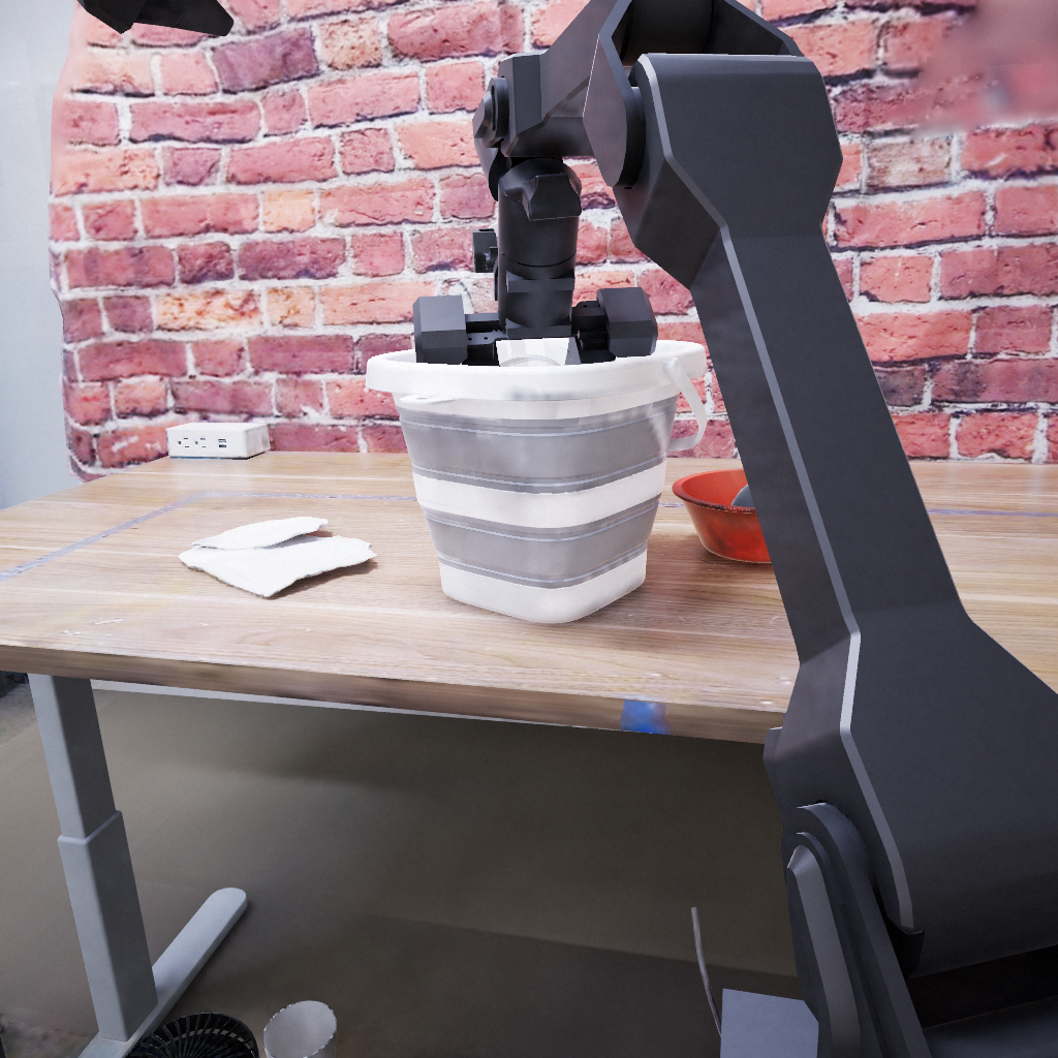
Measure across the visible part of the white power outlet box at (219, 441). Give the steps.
Real size ≈ 15.6 cm
Edges: (166, 441), (269, 441)
Size in pixels = 269 - 166 = 103 px
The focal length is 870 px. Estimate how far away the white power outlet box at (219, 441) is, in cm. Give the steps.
Distance from the camera = focal length * real size / size in pixels = 870 * 15.6 / 103 = 131.8 cm
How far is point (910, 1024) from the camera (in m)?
0.202
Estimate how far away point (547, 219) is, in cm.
58.5
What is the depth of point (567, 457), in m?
0.618
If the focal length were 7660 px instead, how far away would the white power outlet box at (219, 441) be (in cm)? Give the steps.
Distance from the camera = focal length * real size / size in pixels = 7660 * 15.6 / 103 = 1160.2 cm
